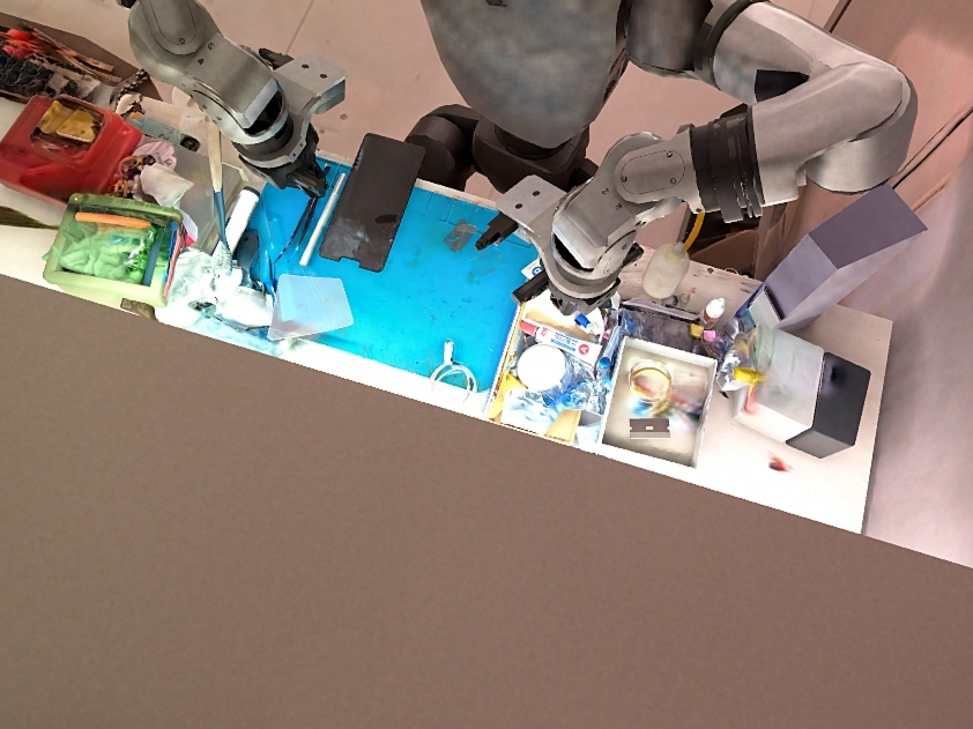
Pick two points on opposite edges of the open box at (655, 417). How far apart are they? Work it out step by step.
Actual size: about 11.8 cm
Edge pixels: (643, 465), (673, 347)
Apparent size = sqrt((673 - 643)^2 + (465 - 347)^2) = 122 px
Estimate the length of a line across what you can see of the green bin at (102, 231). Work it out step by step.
Actual size: about 10.8 cm
Edge pixels: (58, 232), (169, 265)
Apparent size = sqrt((169 - 58)^2 + (265 - 232)^2) = 116 px
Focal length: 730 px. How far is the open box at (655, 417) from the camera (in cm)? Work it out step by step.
Distance = focal length * actual size / apparent size = 730 * 11.8 / 122 = 70.6 cm
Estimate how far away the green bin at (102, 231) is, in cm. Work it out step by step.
Distance = focal length * actual size / apparent size = 730 * 10.8 / 116 = 68.0 cm
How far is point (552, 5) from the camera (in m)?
0.578
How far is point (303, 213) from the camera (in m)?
0.773
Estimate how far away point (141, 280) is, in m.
0.694
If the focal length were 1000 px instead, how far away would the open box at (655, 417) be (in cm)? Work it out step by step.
Distance = focal length * actual size / apparent size = 1000 * 11.8 / 122 = 96.7 cm
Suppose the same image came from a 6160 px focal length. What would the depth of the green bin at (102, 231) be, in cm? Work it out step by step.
Distance = focal length * actual size / apparent size = 6160 * 10.8 / 116 = 573.5 cm
